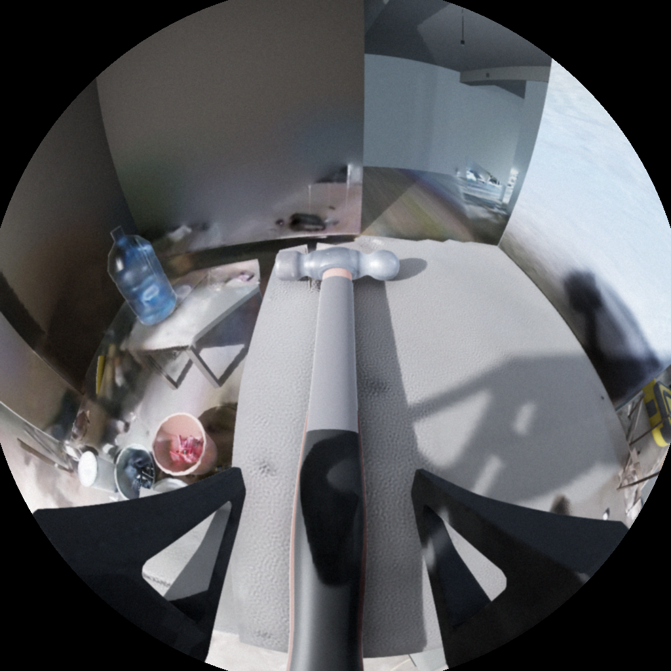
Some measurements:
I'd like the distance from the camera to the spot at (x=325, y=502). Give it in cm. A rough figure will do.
8
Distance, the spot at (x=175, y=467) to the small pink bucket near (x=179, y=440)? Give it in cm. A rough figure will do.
14
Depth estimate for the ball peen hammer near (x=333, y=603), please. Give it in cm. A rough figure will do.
5
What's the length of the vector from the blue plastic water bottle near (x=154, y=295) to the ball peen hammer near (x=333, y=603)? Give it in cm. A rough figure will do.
122
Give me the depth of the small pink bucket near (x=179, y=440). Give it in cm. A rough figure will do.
86
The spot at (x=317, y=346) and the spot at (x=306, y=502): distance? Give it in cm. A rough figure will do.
9
